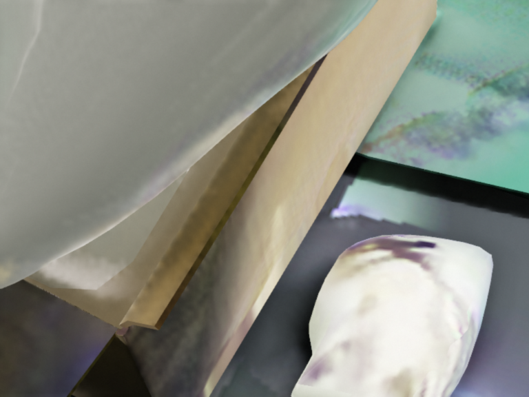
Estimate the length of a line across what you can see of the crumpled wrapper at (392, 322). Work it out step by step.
True span ~ 8.4 cm
Endpoints: (315, 303), (474, 343)
Span in the image = sqrt((474 - 315)**2 + (343 - 303)**2) = 164 px
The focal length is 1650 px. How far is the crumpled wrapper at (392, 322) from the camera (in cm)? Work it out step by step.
Depth = focal length * true span / span in the image = 1650 * 8.4 / 164 = 84.5 cm
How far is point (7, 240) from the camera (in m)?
0.56
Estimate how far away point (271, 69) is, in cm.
60.2
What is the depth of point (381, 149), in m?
0.90
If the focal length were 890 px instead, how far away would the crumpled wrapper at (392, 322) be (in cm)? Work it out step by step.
Depth = focal length * true span / span in the image = 890 * 8.4 / 164 = 45.6 cm
